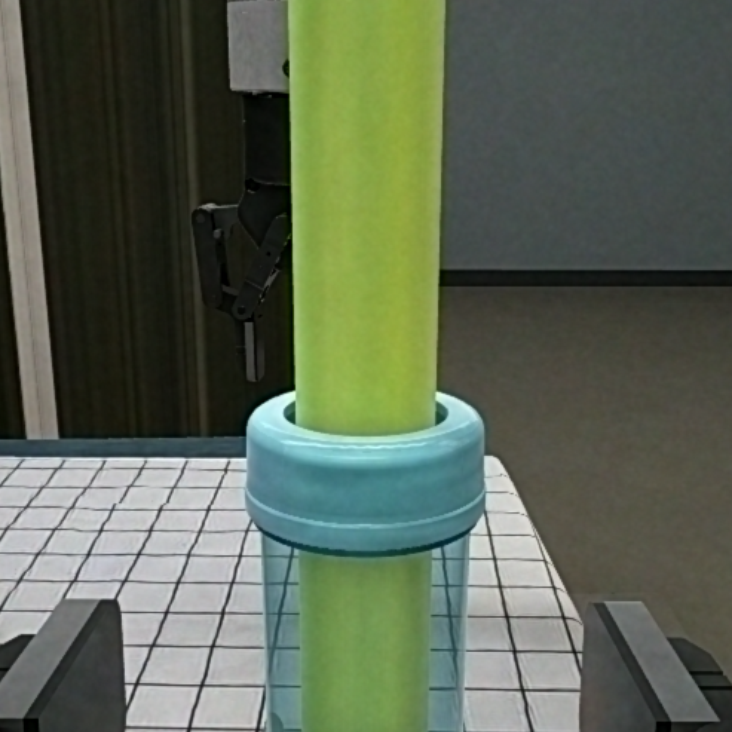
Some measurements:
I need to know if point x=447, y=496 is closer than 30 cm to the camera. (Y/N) Y
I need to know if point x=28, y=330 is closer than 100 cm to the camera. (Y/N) N
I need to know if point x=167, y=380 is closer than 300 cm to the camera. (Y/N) Y
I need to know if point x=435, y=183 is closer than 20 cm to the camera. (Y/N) Y
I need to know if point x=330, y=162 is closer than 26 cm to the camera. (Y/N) Y
